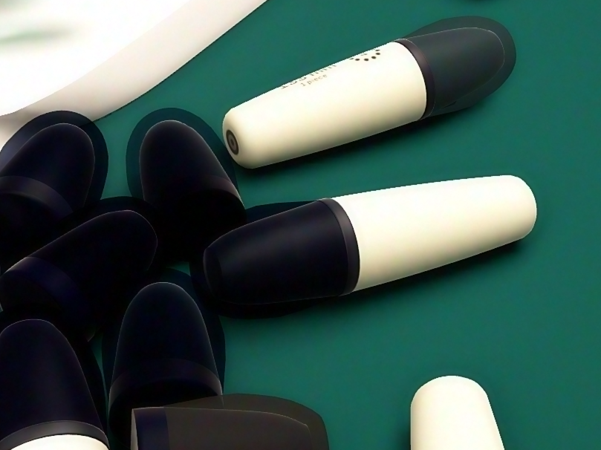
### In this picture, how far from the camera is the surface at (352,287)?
0.407 m

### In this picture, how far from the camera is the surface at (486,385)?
0.400 m

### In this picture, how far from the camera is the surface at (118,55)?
0.480 m

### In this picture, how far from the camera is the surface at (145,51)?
0.493 m

